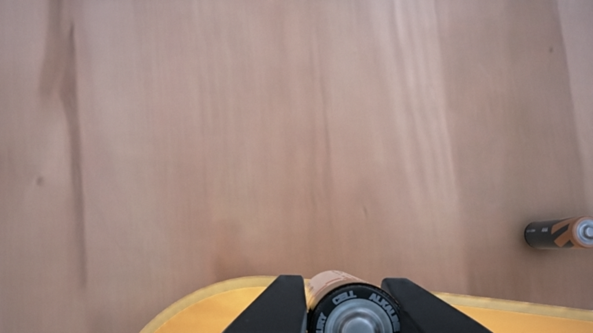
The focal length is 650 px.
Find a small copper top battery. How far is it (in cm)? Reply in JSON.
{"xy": [570, 228], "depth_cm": 20.4}
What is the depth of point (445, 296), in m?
0.161
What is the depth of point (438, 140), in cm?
24.9
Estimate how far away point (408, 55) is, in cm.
25.3
